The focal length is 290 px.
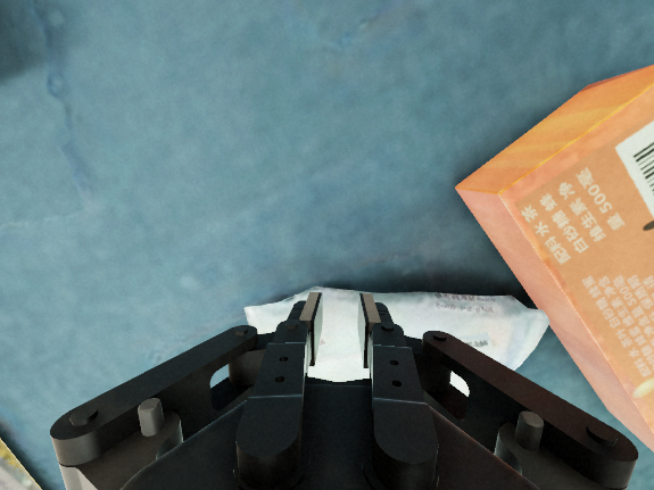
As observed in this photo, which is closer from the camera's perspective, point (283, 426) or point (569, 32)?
point (283, 426)

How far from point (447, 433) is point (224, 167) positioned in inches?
7.12

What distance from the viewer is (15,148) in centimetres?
19.2

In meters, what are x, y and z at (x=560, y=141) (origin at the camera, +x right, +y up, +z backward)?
(0.106, 0.046, -0.131)

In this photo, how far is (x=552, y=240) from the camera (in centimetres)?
13.4

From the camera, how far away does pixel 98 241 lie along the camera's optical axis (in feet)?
0.671

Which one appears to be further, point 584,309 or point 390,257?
point 390,257

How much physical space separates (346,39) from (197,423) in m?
0.194

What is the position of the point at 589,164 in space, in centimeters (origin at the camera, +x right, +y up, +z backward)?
(11.6, 3.5, -12.5)

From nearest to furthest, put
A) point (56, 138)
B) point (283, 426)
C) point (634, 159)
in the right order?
1. point (283, 426)
2. point (634, 159)
3. point (56, 138)

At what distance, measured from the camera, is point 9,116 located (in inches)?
7.40

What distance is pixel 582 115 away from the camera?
0.451 ft

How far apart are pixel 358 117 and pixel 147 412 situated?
17.1cm

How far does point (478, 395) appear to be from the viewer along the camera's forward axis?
8.1cm

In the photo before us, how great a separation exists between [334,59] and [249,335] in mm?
157

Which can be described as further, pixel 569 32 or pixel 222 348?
pixel 569 32

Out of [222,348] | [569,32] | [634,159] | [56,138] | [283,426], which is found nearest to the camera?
[283,426]

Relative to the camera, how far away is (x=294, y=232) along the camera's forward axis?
19.5cm

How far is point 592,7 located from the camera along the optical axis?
158mm

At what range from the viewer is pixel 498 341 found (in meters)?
0.176

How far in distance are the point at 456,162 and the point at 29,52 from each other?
260 millimetres

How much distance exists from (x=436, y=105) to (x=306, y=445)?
18.2 centimetres

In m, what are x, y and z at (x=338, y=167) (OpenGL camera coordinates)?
(0.008, 0.048, -0.184)
